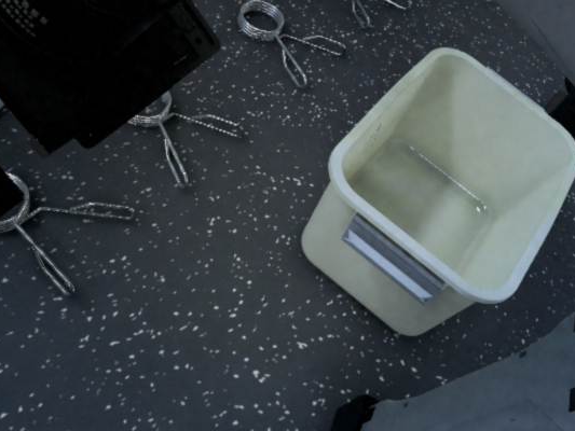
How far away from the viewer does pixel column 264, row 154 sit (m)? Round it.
0.73
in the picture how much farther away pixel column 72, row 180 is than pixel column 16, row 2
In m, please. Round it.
0.44
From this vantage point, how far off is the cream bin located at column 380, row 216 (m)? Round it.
0.54
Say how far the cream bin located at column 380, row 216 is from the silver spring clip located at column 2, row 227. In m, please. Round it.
0.33
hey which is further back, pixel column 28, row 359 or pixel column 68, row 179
pixel column 68, row 179
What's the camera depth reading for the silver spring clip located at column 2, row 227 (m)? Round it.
0.58
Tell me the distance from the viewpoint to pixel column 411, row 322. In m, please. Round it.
0.62
